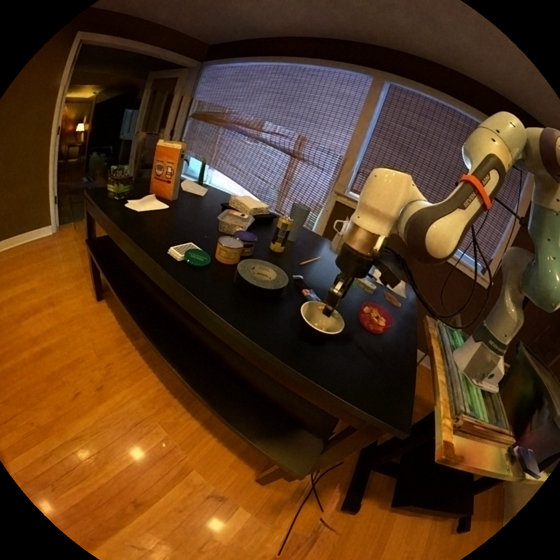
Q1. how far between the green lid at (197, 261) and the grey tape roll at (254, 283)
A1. 21.1 centimetres.

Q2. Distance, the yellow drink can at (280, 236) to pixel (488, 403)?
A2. 95.7 centimetres.

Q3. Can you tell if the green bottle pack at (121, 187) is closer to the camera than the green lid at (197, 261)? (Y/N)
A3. N.

